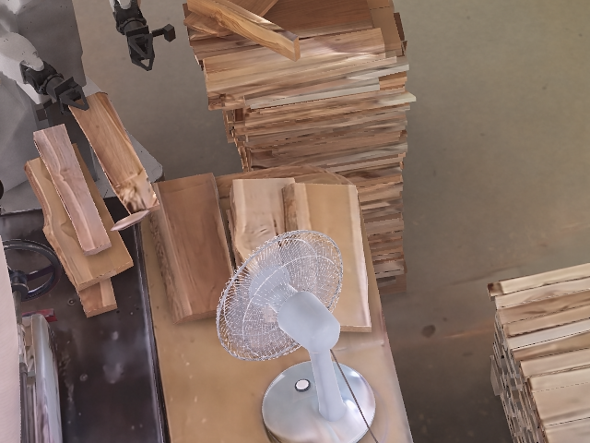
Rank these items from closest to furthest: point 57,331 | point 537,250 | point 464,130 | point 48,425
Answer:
point 48,425 < point 57,331 < point 537,250 < point 464,130

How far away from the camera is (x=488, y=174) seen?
230.91 inches

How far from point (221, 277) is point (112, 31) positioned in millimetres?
2217

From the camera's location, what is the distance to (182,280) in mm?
4464

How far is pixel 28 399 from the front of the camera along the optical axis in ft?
13.378

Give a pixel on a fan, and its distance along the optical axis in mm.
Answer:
(294, 312), 3873 mm

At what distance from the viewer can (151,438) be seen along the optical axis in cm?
416.3

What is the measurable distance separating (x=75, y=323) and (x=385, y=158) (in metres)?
1.107

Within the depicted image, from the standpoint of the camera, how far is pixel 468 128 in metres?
6.012

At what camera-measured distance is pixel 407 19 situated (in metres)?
6.394

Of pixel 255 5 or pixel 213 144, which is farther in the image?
pixel 213 144

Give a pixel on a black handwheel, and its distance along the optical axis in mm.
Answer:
[16, 281], 4232 mm

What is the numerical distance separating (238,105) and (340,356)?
0.757 metres

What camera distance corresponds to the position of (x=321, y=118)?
4784 mm

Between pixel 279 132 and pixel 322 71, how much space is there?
0.294 m

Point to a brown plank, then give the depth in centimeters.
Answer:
(98, 302), 442.1 centimeters

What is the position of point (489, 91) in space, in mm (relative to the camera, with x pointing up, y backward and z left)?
(456, -6123, -684)

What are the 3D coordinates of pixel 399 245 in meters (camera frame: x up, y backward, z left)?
(-0.072, -5.355, -0.322)

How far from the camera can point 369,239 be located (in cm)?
527.8
